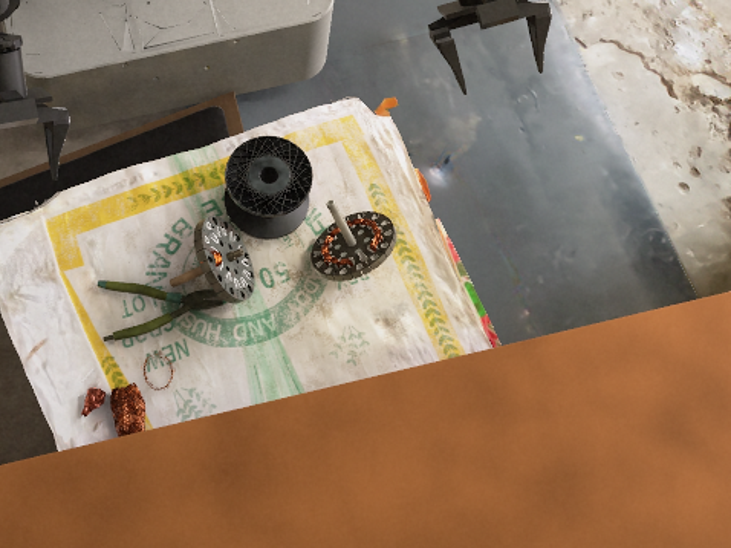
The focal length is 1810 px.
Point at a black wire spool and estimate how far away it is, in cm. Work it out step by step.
Position in the image: (277, 207)
Endpoints: (269, 136), (269, 240)
Apparent size = 240 - 136 = 104 px
Real size: about 14.6 cm
Depth = focal length * real size / apparent size = 1810 * 14.6 / 104 = 254.1 cm
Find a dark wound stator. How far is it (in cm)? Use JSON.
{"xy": [335, 253], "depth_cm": 250.4}
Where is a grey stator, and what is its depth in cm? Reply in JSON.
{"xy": [227, 274], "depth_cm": 244.5}
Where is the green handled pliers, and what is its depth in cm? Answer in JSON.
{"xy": [190, 303], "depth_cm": 250.4}
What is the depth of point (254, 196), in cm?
248.9
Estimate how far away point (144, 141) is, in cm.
283.4
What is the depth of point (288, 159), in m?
2.504
